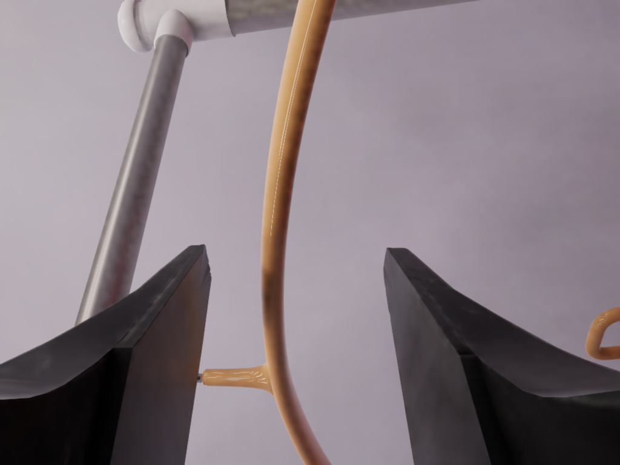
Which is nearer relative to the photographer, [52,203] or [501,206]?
[501,206]

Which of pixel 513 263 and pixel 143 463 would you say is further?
pixel 513 263

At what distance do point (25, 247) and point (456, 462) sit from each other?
1.891ft

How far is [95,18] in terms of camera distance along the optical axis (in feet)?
1.82

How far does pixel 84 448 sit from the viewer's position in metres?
0.07

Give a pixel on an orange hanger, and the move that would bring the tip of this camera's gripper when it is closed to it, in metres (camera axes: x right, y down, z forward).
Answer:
[293, 83], offset (0.000, -0.031, -0.038)

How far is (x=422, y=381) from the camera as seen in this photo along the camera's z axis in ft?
0.36

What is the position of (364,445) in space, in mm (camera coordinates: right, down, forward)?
(52, 200, 529)

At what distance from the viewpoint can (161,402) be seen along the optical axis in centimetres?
10.4

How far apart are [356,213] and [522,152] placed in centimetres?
15.8

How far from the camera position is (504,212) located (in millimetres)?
507

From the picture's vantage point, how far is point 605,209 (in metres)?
0.49

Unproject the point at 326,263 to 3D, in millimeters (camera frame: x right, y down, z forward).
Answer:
(16, 29, 530)

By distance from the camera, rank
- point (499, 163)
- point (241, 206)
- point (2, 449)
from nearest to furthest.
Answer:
point (2, 449), point (499, 163), point (241, 206)

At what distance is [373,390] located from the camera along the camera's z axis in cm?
52.7

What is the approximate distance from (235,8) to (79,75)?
1.080 feet

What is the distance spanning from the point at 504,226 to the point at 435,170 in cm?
8.0

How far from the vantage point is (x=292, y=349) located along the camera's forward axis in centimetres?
53.7
